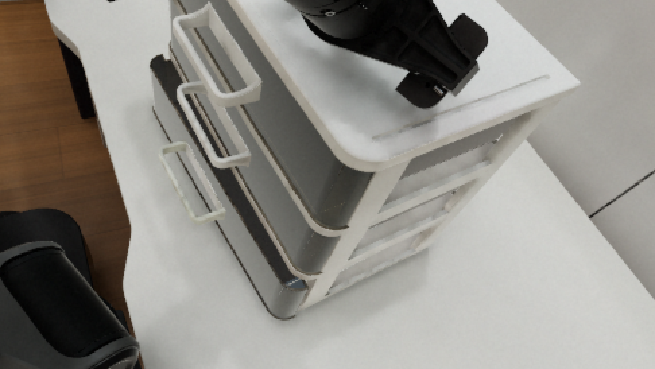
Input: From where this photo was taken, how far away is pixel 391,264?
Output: 58.5 centimeters
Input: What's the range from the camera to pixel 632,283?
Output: 65.3 centimeters
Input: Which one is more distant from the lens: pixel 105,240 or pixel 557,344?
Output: Pixel 105,240
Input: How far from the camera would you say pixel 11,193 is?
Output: 129.7 centimeters
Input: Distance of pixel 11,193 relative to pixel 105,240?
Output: 29.4 centimeters
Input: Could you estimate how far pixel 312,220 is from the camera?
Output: 37.3 centimeters
